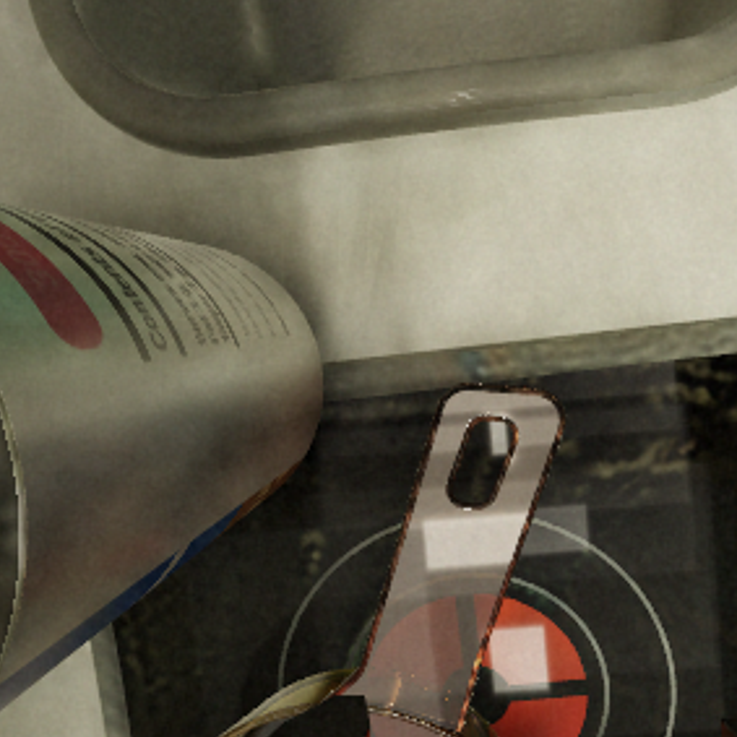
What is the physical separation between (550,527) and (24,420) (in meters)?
0.10

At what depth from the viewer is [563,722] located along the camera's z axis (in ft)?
0.41

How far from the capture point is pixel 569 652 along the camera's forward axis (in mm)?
122

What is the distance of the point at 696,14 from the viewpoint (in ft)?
0.41

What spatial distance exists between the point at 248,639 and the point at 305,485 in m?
0.04

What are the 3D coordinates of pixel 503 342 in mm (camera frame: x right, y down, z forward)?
(34, -6, 119)

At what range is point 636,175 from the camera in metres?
0.11

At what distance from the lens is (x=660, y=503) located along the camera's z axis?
4.41 inches

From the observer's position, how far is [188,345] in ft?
0.26

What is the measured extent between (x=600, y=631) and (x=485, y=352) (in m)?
0.07

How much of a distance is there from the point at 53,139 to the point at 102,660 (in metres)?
0.12

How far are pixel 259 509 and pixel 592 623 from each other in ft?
0.27

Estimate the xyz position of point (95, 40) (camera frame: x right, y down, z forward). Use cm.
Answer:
(-5.5, -7.3, 13.0)

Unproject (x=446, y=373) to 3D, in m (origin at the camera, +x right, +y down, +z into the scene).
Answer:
(0.021, 0.001, 0.120)

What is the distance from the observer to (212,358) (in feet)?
0.28

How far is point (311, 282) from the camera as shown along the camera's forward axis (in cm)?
13.0

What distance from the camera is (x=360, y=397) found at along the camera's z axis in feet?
0.41

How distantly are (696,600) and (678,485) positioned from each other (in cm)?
2.8
